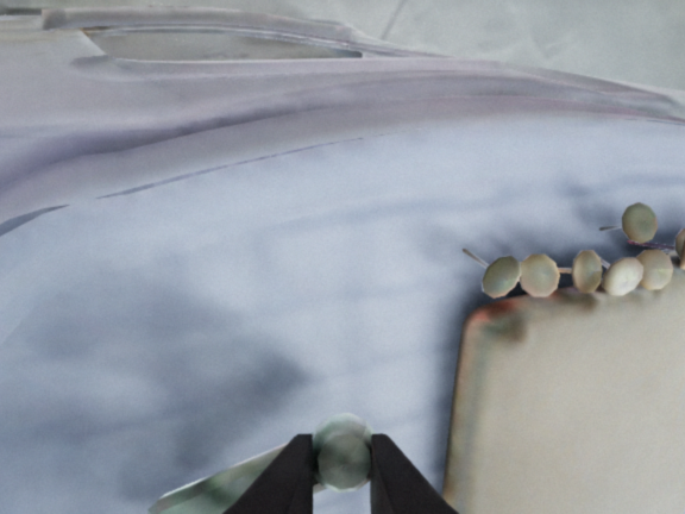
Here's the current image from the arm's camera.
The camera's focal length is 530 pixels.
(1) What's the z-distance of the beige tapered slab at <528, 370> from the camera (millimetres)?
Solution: 128 millimetres.
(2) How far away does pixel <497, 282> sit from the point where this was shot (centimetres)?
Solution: 11.5 centimetres.
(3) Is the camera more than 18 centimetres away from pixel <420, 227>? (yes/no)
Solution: No.
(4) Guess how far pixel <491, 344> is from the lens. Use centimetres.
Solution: 12.4 centimetres.
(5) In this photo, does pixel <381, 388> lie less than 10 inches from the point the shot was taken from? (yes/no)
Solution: Yes.
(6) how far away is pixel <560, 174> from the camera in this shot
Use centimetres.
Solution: 14.1 centimetres.
